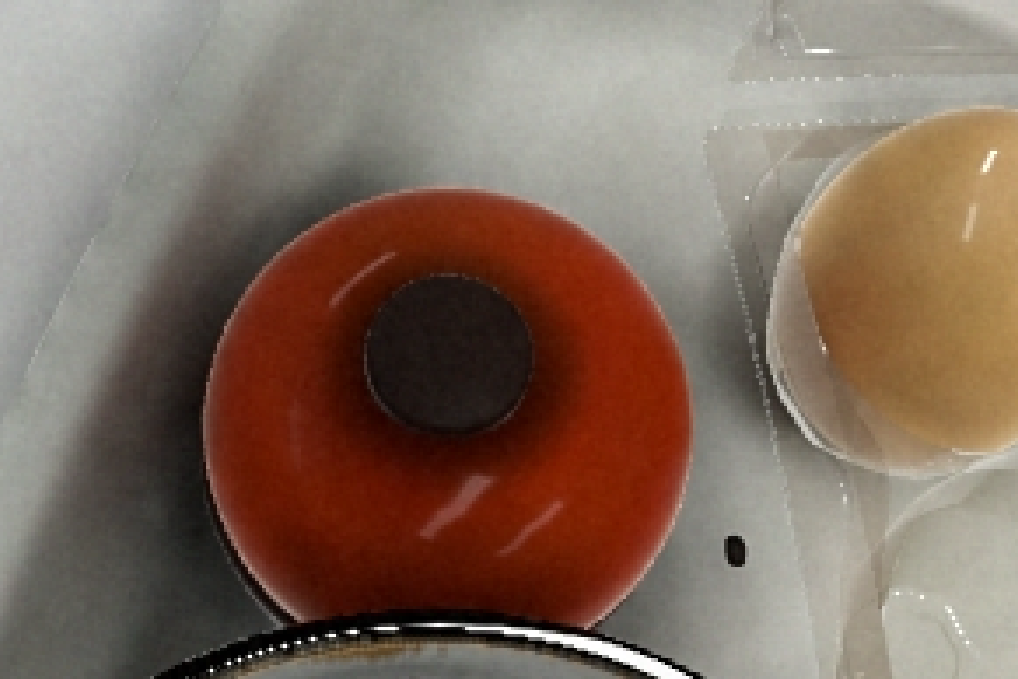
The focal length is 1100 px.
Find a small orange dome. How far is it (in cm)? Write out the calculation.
Position in the image: (348, 442)
Endpoints: (203, 404), (691, 409)
Span in pixels = sqrt((691 - 203)^2 + (409 - 404)^2) = 488 px
True span ≈ 6.2 cm
Distance from the camera = focal length * true span / span in pixels = 1100 * 6.2 / 488 = 14.0 cm
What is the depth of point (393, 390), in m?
0.123
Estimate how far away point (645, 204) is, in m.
0.184
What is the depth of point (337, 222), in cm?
14.5
